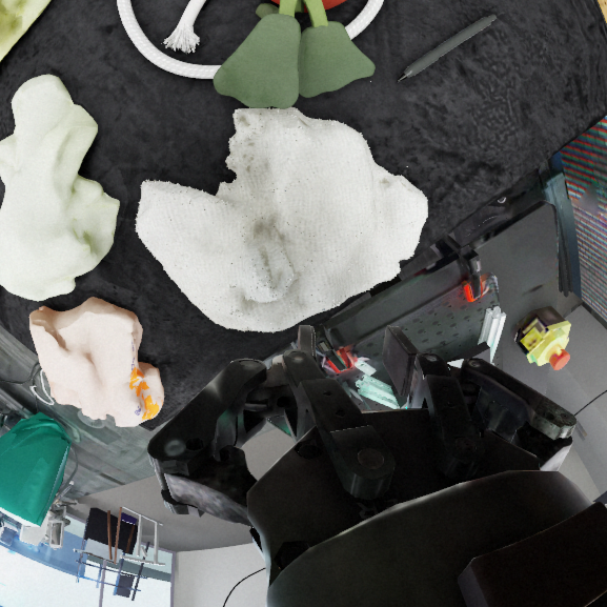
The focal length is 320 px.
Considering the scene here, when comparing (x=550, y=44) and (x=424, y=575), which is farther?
(x=550, y=44)

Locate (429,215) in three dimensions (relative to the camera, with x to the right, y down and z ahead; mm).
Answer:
(137, -95, 318)

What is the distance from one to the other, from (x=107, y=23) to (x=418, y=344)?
1.854 ft

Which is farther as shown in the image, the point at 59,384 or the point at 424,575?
the point at 59,384

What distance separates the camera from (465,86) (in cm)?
23.8

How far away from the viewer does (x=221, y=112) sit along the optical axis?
0.781 ft

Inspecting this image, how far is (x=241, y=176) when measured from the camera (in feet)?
0.89

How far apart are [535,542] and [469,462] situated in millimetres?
45

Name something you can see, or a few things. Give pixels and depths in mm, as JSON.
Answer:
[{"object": "pen", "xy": [469, 29], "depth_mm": 193}, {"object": "white towel", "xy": [326, 181], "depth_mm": 236}, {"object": "pale green cloth", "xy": [34, 258], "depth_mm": 206}, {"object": "white rope", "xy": [132, 31], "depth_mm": 170}, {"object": "emergency stop button", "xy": [546, 328], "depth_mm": 451}]

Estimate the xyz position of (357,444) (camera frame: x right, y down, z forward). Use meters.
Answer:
(0.012, 0.032, 0.068)

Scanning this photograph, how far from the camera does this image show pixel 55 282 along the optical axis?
0.26 metres

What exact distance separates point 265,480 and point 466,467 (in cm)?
4.9

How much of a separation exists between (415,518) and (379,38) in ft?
1.05

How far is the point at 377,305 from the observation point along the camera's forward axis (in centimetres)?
43.6

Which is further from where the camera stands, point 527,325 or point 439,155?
point 527,325

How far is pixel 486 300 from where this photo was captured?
444 millimetres

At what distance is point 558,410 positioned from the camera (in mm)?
83

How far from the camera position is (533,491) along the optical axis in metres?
0.03
